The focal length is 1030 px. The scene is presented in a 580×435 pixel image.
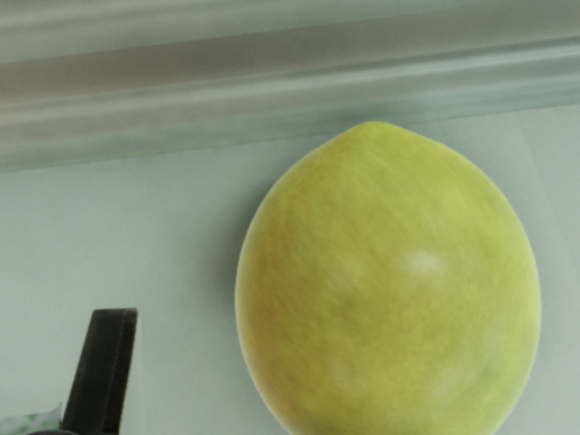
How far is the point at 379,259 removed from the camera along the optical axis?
0.172 meters

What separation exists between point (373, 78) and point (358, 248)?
52 millimetres

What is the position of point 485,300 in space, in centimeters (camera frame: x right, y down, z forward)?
(3.3, 1.4, 17.6)

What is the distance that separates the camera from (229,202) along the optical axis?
22.2 centimetres

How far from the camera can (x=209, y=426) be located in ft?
0.787

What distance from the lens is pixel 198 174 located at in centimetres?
21.9

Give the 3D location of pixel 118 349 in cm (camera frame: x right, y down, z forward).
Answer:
(-2.3, 1.8, 13.9)

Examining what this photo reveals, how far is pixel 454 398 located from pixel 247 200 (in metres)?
0.068

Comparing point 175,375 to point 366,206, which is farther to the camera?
point 175,375

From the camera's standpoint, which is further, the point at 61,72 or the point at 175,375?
the point at 175,375

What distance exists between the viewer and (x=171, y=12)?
20.5 centimetres

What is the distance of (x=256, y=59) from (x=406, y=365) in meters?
0.072

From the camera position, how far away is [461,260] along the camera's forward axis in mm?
174

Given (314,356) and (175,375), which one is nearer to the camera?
(314,356)

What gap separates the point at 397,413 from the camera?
177 mm

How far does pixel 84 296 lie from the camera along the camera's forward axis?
226mm

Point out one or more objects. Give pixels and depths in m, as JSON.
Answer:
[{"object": "yellow lemon", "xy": [383, 283], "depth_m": 0.172}]

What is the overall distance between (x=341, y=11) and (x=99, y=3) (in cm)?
4.9
